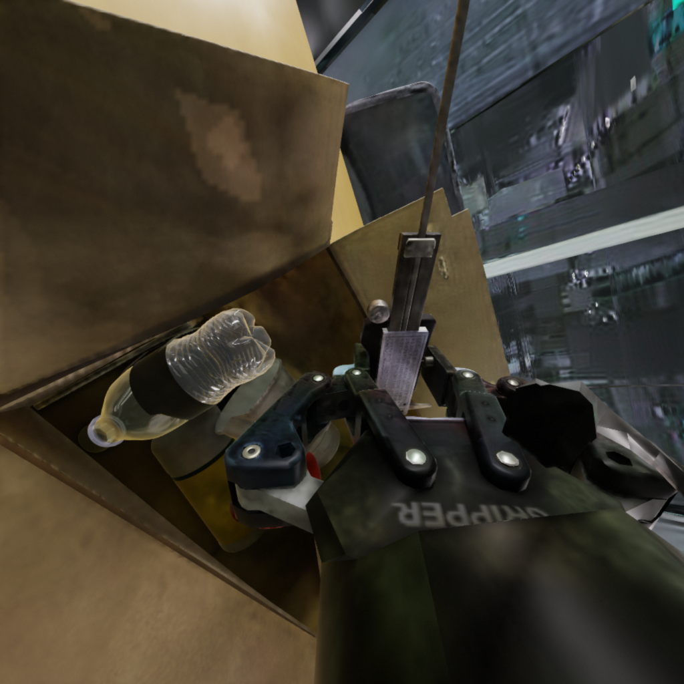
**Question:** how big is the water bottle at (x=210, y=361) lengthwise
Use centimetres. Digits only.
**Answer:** 16.6

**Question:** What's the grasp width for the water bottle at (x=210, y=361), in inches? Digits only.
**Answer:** 2.4

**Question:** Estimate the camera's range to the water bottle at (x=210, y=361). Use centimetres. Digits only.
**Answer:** 19.5

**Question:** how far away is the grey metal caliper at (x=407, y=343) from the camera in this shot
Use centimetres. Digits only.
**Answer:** 13.9

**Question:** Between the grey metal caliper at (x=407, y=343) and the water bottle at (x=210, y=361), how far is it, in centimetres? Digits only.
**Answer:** 14.5

